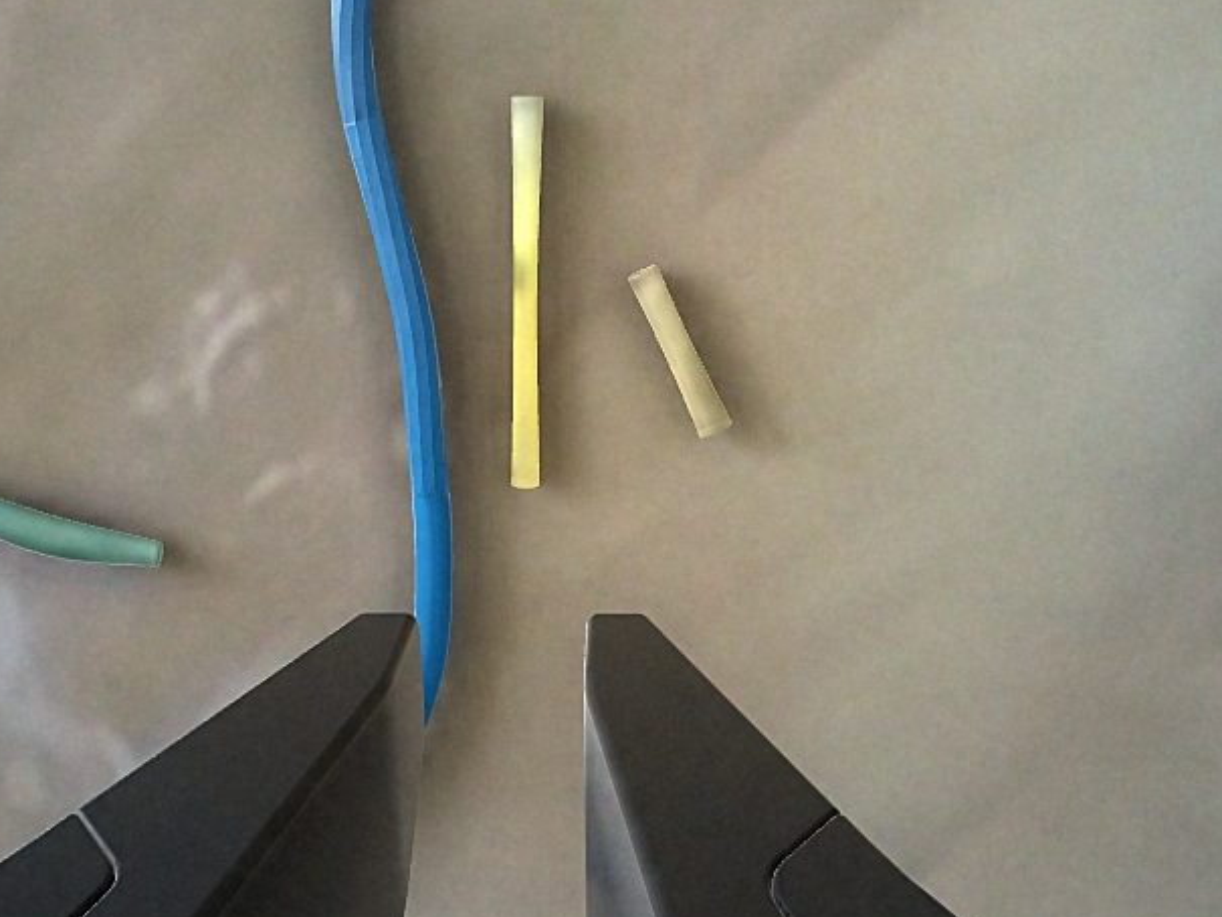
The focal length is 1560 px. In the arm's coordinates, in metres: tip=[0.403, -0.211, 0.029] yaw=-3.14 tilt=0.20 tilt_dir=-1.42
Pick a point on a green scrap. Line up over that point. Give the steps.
Green scrap: pixel (81, 538)
Going straight down, the gripper lands at: (545, 539)
Error right in the picture ~ -0.044 m
Error up in the picture ~ 0.001 m
Picture right, in the arm's axes = (cos(yaw), sin(yaw)) = (cos(-3.14), sin(-3.14)) = (-1.000, -0.002)
Picture up, in the arm's axes = (-sin(yaw), cos(yaw)) = (0.002, -1.000)
Move = error right * picture right + error up * picture up = -0.044 * (-1.000, -0.002) + 0.001 * (0.002, -1.000) = (0.044, -0.001) m
Target = tip + move = (0.403, -0.211) + (0.044, -0.001) = (0.447, -0.212) m
Distance to move = sqrt(0.044**2 + (-0.001)**2) = 0.044 m
Lined up to begin with (within 0.02 m)? 0.044 >= 0.02, so no
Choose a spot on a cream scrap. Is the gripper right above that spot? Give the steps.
Cream scrap: pixel (647, 287)
Going straight down, the gripper lands at: (545, 539)
Error right in the picture ~ 0.010 m
Error up in the picture ~ 0.025 m
Picture right, in the arm's axes = (cos(yaw), sin(yaw)) = (cos(-3.14), sin(-3.14)) = (-1.000, -0.002)
Picture up, in the arm's axes = (-sin(yaw), cos(yaw)) = (0.002, -1.000)
Move = error right * picture right + error up * picture up = 0.010 * (-1.000, -0.002) + 0.025 * (0.002, -1.000) = (-0.010, -0.025) m
Target = tip + move = (0.403, -0.211) + (-0.010, -0.025) = (0.393, -0.236) m
Distance to move = sqrt((-0.010)**2 + (-0.025)**2) = 0.027 m
Lined up (within 0.02 m)? 0.027 >= 0.02, so no
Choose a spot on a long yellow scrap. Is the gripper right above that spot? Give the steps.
Long yellow scrap: pixel (524, 396)
Going straight down, the gripper lands at: (545, 539)
Error right in the picture ~ -0.002 m
Error up in the picture ~ 0.015 m
Picture right, in the arm's axes = (cos(yaw), sin(yaw)) = (cos(-3.14), sin(-3.14)) = (-1.000, -0.002)
Picture up, in the arm's axes = (-sin(yaw), cos(yaw)) = (0.002, -1.000)
Move = error right * picture right + error up * picture up = -0.002 * (-1.000, -0.002) + 0.015 * (0.002, -1.000) = (0.002, -0.015) m
Target = tip + move = (0.403, -0.211) + (0.002, -0.015) = (0.405, -0.226) m
Distance to move = sqrt(0.002**2 + (-0.015)**2) = 0.015 m
Lined up (within 0.02 m)? 0.015 < 0.02, so yes
